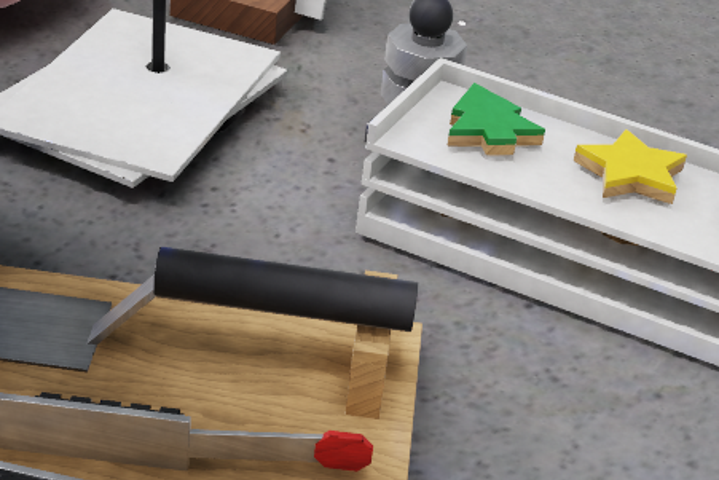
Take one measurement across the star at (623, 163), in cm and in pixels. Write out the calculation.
Actual size ≈ 3.7 cm
Opposite edges: (574, 159), (682, 169)
Size in pixels = √((682 − 574)² + (169 − 159)²) = 108 px
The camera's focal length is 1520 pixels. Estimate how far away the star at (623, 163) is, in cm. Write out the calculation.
Distance = focal length × actual size / size in pixels = 1520 × 3.7 / 108 = 52.1 cm
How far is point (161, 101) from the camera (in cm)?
55.8
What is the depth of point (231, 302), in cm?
43.6
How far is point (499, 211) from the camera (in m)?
0.509
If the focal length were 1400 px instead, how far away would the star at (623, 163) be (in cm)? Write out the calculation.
Distance = focal length × actual size / size in pixels = 1400 × 3.7 / 108 = 48.0 cm
